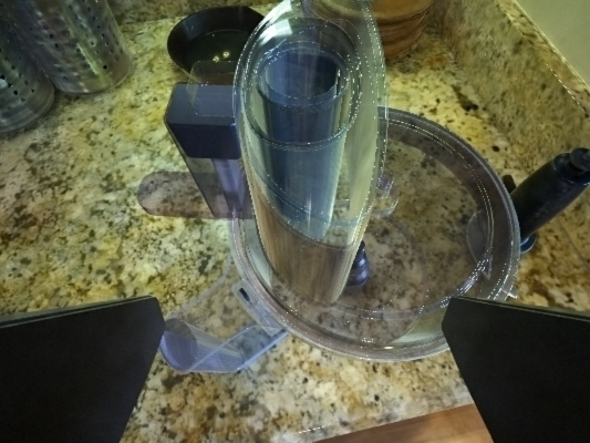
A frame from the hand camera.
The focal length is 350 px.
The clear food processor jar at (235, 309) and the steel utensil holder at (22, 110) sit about forty-five centimetres from each other.
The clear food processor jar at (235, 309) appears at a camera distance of twenty-two centimetres.
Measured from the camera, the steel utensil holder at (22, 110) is forty-six centimetres away.
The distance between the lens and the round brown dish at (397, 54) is fifty-three centimetres.
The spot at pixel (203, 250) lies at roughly thirty-nine centimetres from the camera.
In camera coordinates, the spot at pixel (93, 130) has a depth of forty-eight centimetres.
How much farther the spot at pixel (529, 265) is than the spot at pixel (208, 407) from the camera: six centimetres.
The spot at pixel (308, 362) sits thirty-four centimetres from the camera.
